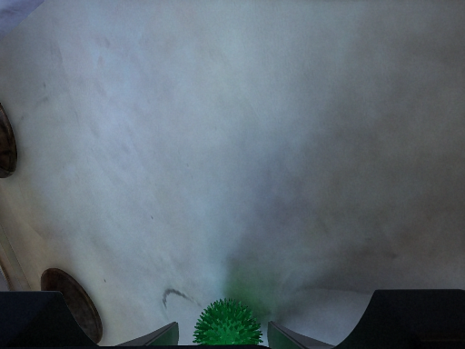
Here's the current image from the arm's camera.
left/right + up/down from the gripper axis to the spot at pixel (263,96) -> I'd say 2.0 cm right and 12.7 cm up.
Robot self-check: advance 2 cm in gripper direction; still short of the spot at pixel (184,144)? -> Yes.
I want to know how far the spot at pixel (190,288) is from the camera. -> About 17.0 cm.
